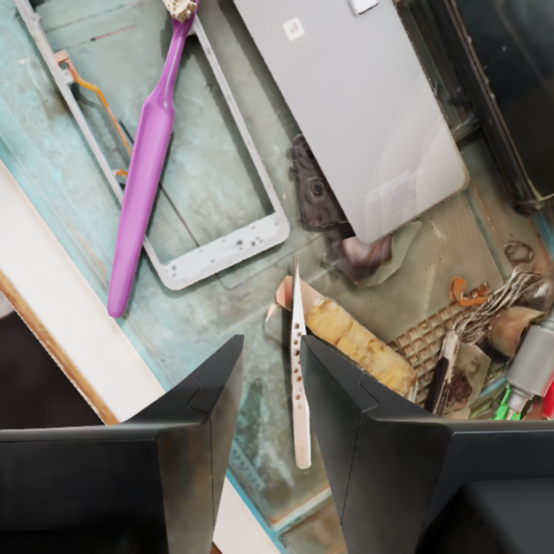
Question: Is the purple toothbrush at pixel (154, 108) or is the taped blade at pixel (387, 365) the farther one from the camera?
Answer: the taped blade

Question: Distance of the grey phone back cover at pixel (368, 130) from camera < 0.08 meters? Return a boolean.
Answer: false

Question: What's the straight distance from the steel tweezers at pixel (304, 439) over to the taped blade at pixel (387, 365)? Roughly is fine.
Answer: roughly 0.07 meters

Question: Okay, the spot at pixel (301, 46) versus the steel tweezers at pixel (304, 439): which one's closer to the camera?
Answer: the spot at pixel (301, 46)

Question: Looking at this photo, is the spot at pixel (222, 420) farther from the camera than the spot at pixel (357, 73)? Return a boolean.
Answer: false

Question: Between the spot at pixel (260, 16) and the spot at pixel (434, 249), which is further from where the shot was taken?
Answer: the spot at pixel (434, 249)

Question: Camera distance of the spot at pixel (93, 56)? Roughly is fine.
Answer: roughly 0.13 meters

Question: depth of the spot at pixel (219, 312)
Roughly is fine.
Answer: roughly 0.15 meters

